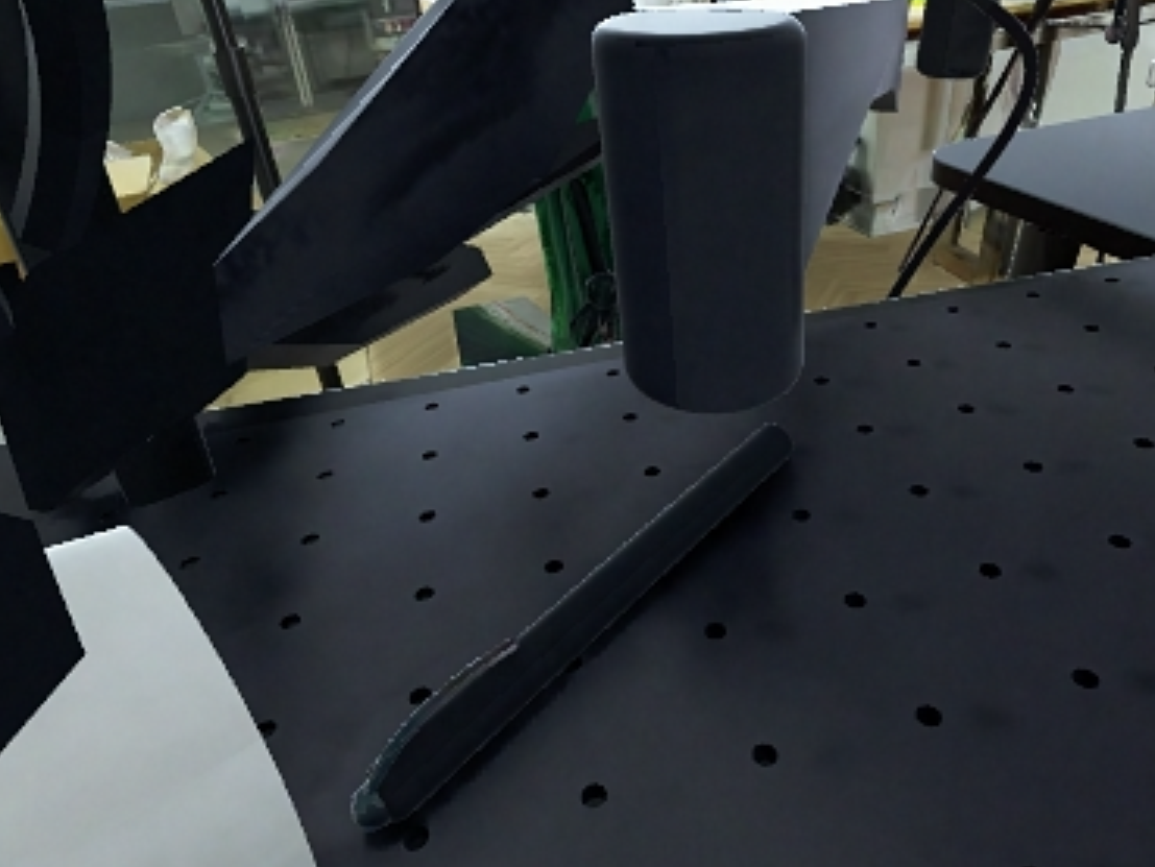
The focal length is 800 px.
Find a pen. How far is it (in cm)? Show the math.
Pixel: (602, 593)
Endpoints: (354, 819), (773, 422)
Span in the image = √((773 − 354)² + (819 − 422)²) = 577 px
Actual span ≈ 12.8 cm
Depth = focal length × actual span ÷ span in the image = 800 × 12.8 ÷ 577 = 17.7 cm
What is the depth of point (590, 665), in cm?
16.1
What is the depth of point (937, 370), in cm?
24.5
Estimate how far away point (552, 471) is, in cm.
22.2
